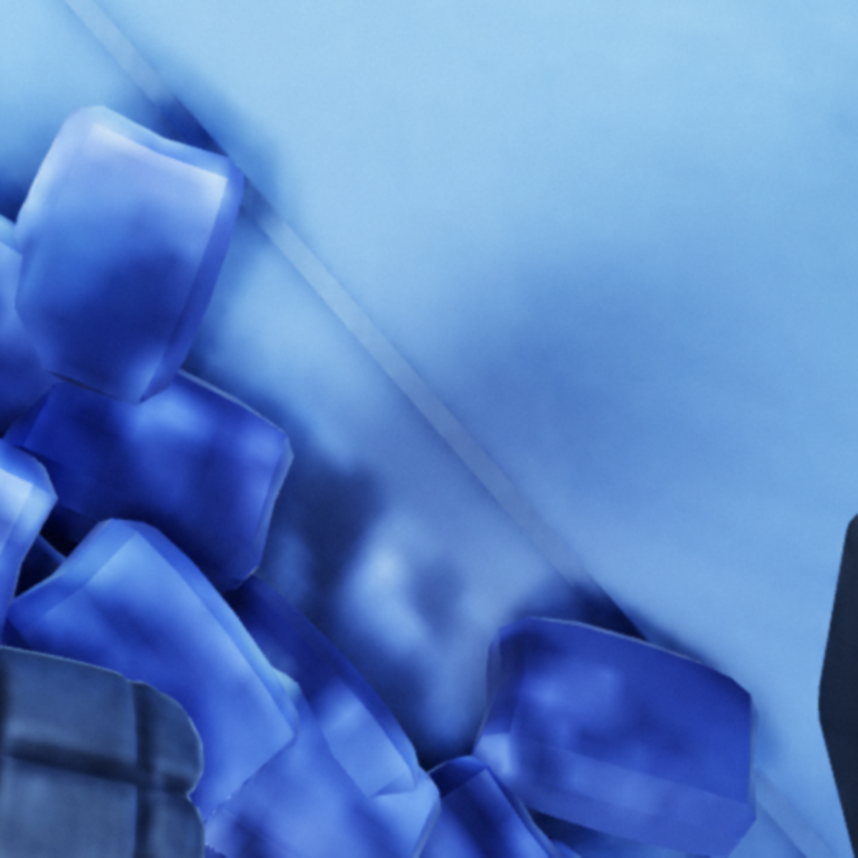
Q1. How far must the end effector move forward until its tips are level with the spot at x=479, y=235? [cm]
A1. 17.8 centimeters

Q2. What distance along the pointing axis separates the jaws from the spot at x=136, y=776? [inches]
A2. 4.7 inches

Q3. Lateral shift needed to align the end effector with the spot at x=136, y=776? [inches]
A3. 0.8 inches left

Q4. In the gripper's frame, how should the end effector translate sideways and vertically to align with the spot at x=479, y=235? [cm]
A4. 3.3 centimeters right and 4.9 centimeters down

